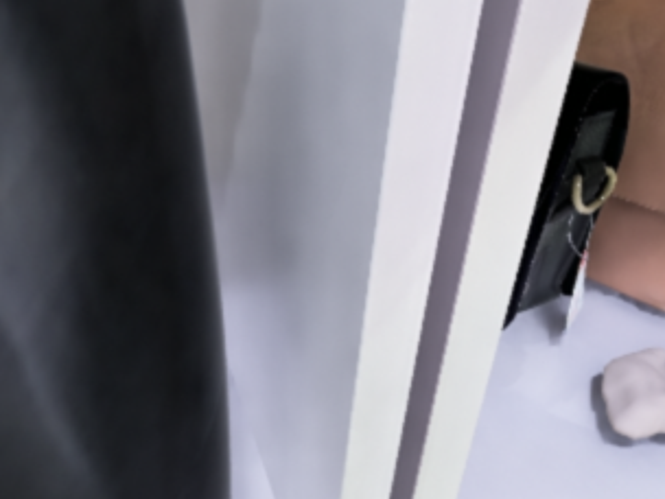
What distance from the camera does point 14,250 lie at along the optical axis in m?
0.099

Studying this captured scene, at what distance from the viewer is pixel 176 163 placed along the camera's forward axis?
110 mm

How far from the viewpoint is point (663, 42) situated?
32.4 centimetres

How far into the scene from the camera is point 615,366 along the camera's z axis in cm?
29.0

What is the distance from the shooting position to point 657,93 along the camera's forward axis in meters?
0.330

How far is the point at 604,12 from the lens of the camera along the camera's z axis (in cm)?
34.2

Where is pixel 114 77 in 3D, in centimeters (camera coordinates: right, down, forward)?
(-3.6, -2.8, 9.5)

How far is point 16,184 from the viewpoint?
0.094m

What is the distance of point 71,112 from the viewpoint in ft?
0.307

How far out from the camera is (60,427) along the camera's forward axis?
0.405 feet

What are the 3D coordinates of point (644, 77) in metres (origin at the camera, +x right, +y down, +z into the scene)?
(0.163, -0.094, 0.333)

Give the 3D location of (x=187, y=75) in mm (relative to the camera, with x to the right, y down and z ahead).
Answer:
(-27, -32, 107)
